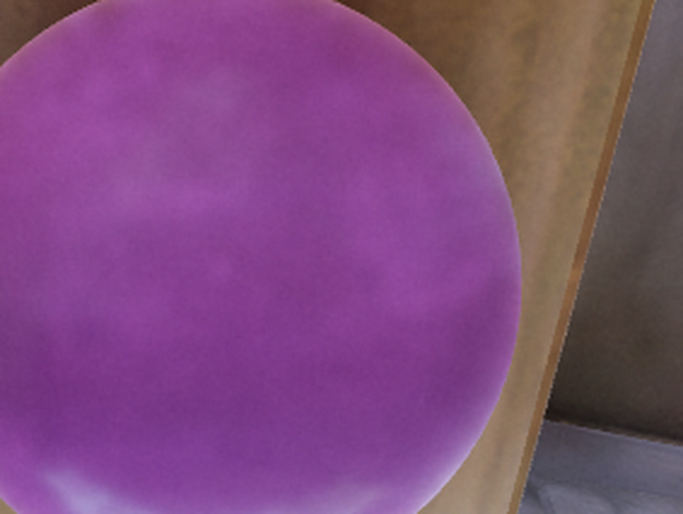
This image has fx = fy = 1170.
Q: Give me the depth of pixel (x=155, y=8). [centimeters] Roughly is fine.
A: 8 cm
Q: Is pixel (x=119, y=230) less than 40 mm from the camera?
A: no
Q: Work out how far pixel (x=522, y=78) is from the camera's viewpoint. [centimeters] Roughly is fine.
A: 12 cm
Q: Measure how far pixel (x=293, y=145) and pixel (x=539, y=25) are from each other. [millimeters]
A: 49 mm
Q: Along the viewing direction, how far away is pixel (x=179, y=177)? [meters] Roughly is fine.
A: 0.07 m
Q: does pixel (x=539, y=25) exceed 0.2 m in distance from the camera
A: no
